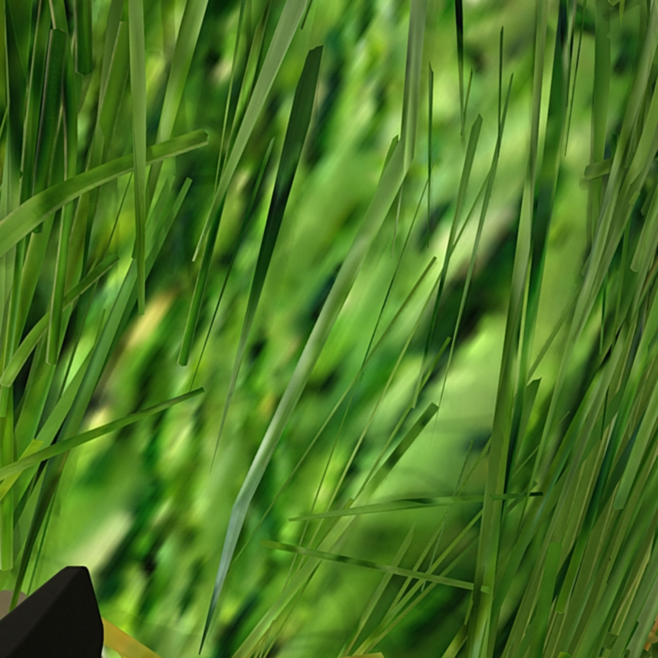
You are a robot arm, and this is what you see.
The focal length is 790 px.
Which is farther out, point [358, 518] or point [512, 379]?
point [358, 518]

camera to point [198, 150] longer than camera to point [529, 577]?
no

does the camera sit more than 8 inches from point [550, 569]
yes

